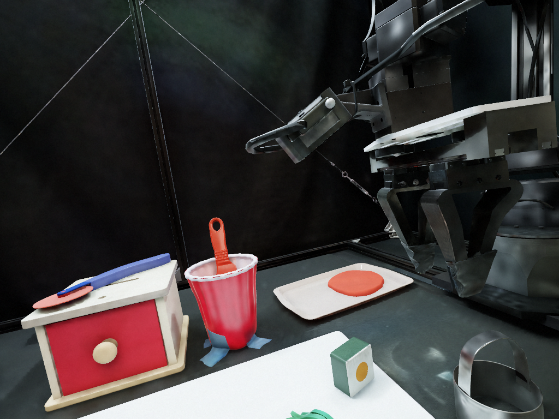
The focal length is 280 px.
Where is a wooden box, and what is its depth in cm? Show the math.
Position in the image: (113, 349)
Edge pixels: (97, 289), (127, 388)
Size in the image = sqrt((127 - 97)**2 + (388 - 289)**2) = 103 px
Actual size ~ 12.5 cm
Depth = focal length * actual size / size in the image = 280 * 12.5 / 103 = 34.0 cm
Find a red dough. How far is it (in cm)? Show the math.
Position in the image: (355, 285)
Edge pixels: (328, 283), (383, 283)
Size in the image = 383 - 328 = 55 px
Actual size ~ 9.8 cm
Depth = focal length * actual size / size in the image = 280 * 9.8 / 55 = 49.9 cm
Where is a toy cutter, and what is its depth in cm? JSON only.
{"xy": [113, 276], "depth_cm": 38.9}
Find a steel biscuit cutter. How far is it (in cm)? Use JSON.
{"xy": [489, 373], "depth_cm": 24.0}
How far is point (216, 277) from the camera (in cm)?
34.1
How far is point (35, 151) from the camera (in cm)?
56.3
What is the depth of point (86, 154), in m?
0.59
